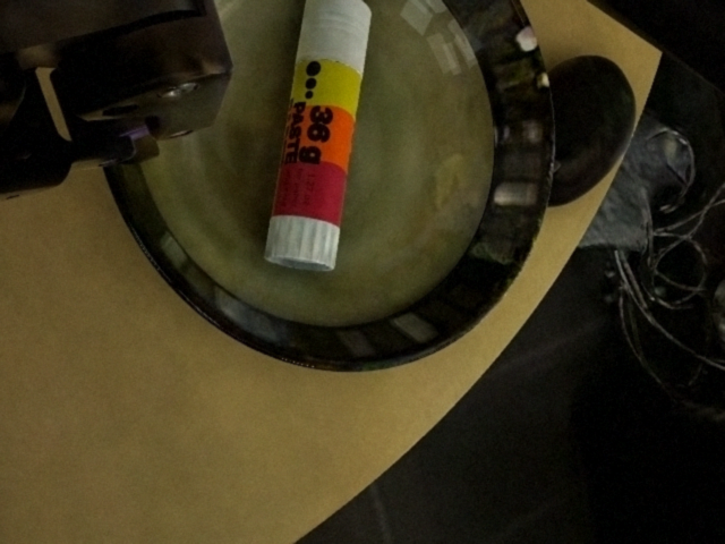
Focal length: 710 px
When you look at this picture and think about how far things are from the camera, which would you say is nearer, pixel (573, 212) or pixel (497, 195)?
pixel (497, 195)

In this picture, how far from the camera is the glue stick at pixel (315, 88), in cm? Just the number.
28.8

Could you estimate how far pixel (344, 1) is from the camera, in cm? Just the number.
29.3

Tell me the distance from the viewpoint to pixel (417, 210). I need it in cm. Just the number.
33.9

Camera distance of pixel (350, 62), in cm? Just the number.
29.3

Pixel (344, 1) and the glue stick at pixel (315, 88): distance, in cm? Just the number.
4.0

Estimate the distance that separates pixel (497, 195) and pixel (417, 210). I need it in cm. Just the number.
3.8

